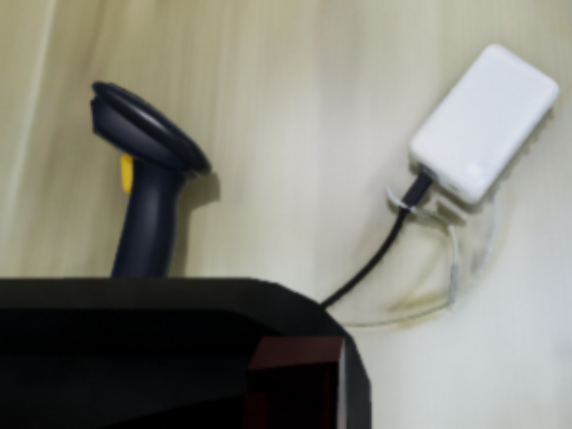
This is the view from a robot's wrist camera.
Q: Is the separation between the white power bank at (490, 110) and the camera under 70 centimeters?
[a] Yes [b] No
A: [a] Yes
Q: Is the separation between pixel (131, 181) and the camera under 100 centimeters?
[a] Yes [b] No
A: [a] Yes
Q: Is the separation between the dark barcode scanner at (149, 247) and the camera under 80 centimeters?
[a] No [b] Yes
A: [b] Yes
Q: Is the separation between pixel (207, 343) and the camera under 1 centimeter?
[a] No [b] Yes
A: [a] No
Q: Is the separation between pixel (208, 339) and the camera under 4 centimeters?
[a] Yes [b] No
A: [a] Yes
